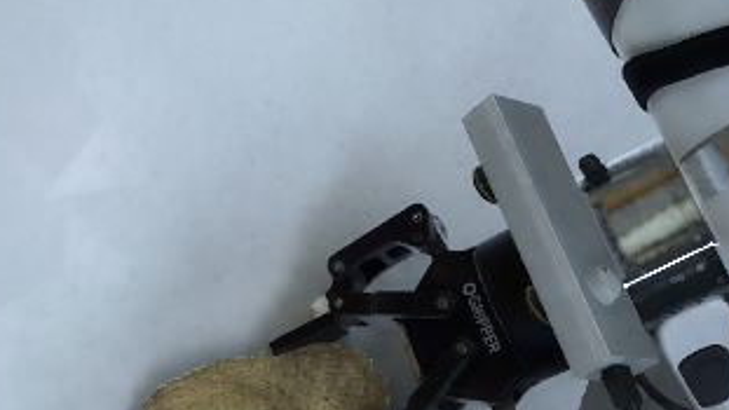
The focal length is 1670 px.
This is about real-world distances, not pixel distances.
The distance from pixel [601, 369] to pixel [221, 71] is 357 mm.
Pixel [352, 118] sits 954 mm from the camera.
The distance from pixel [547, 134] to pixel [702, 3] is 112 mm.
Of pixel [702, 3] and pixel [221, 71], the one in front from the camera's view is pixel [702, 3].
The depth of pixel [228, 336] minus the depth of pixel [547, 134] comes out to 129 mm.
Relative to the camera, pixel [547, 230] sits at a depth of 707 mm.
